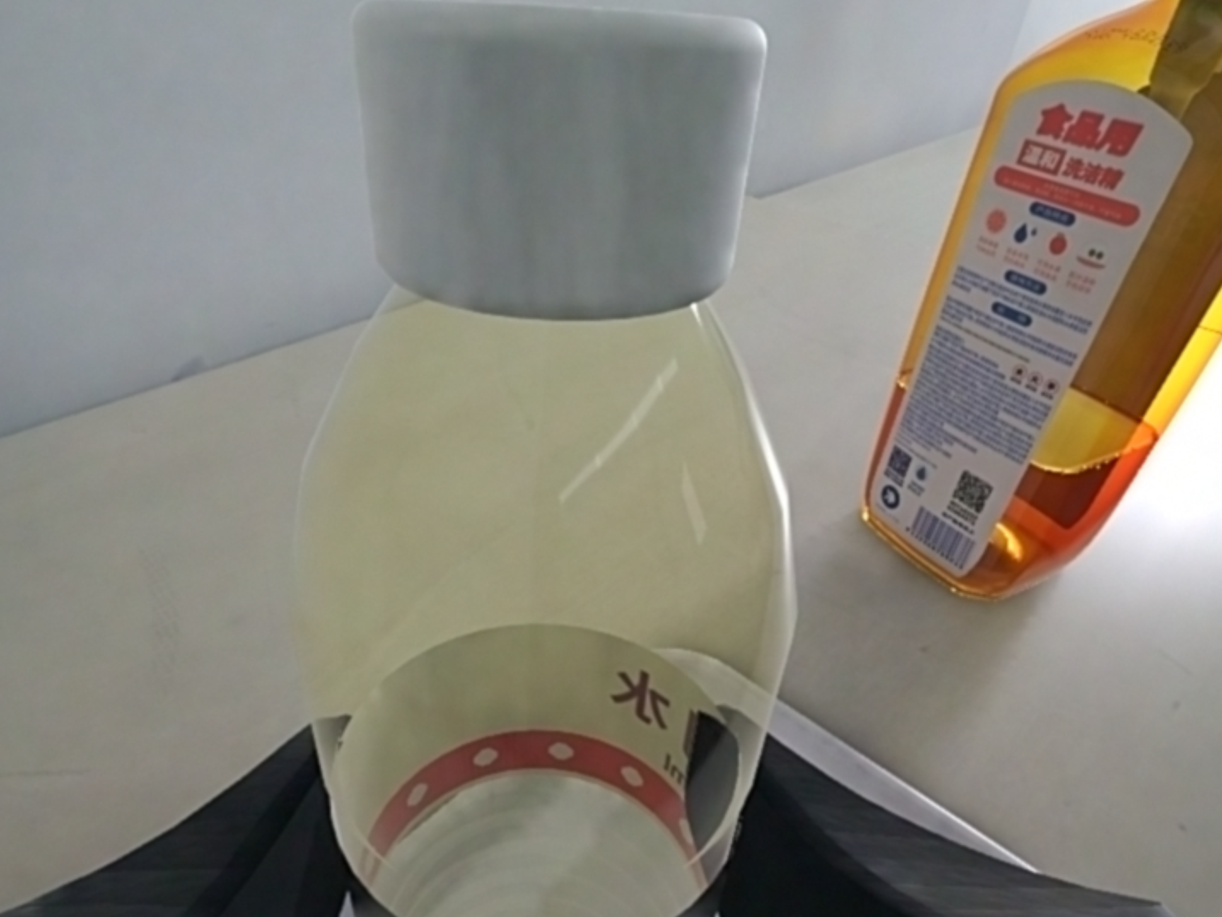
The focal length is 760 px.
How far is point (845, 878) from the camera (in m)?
0.07
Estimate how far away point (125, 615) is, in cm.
31.3
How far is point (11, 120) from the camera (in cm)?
34.9
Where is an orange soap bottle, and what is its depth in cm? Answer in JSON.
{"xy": [1125, 151], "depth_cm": 22.9}
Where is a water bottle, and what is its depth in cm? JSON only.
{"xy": [550, 526], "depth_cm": 5.7}
